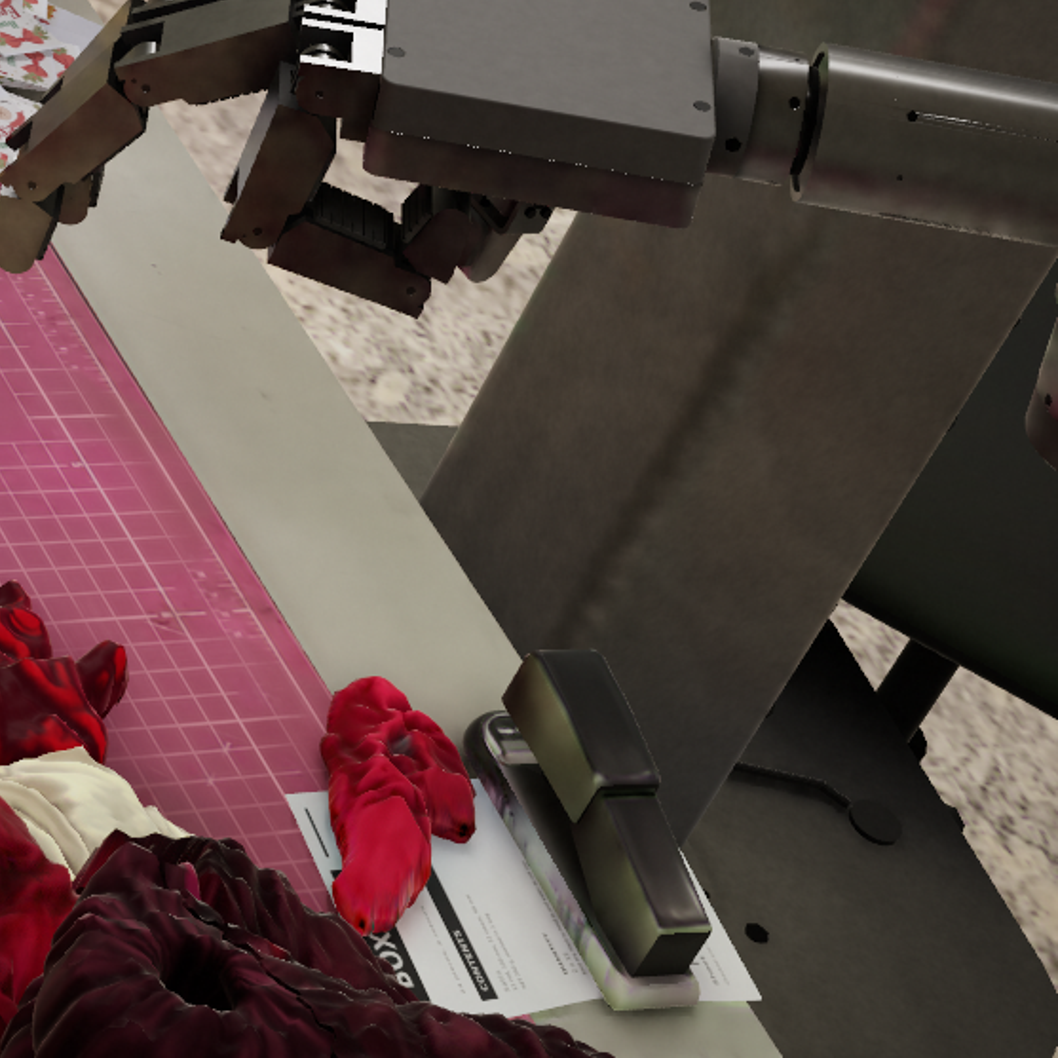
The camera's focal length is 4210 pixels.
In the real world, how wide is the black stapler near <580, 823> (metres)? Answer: 0.05 m
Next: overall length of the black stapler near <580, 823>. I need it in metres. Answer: 0.13 m
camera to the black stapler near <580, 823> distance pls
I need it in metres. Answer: 1.42 m
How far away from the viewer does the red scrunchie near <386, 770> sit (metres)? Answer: 1.41 m
